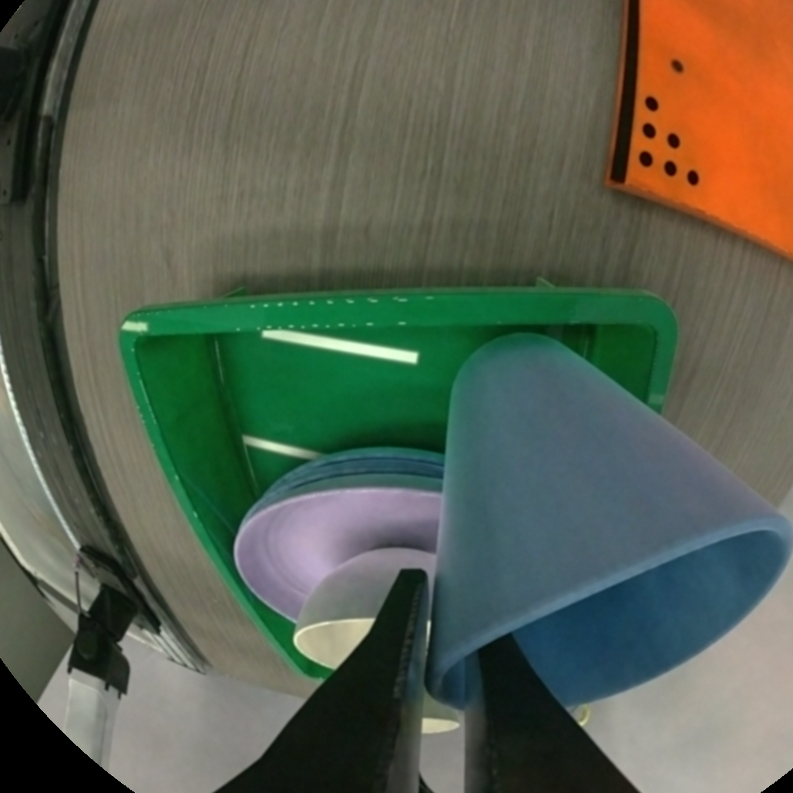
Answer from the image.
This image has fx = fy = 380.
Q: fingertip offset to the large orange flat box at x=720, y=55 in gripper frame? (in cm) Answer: Right: 15.2 centimeters; up: 22.5 centimeters; forward: 5.5 centimeters
